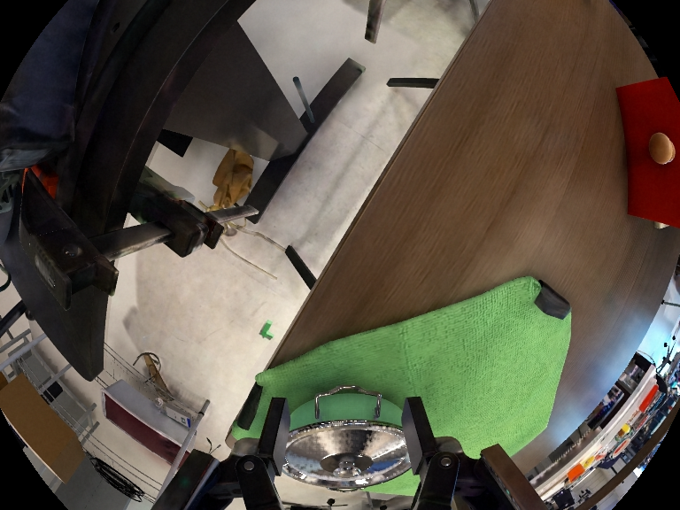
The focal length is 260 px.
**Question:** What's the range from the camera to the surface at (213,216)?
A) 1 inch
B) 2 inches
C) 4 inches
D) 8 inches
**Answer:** D

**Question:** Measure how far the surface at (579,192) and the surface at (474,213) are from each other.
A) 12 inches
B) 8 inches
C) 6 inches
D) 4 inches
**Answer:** D

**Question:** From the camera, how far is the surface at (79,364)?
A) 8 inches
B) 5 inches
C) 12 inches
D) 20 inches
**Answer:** B

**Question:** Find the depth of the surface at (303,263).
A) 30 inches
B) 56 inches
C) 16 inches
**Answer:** A

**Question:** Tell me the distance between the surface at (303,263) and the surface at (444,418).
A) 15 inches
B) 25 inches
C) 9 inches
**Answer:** B

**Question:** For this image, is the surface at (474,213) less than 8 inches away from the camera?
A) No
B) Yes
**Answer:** B

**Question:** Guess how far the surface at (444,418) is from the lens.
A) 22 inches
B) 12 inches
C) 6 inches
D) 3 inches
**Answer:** C

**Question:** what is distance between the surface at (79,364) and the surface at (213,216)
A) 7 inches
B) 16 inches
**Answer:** A

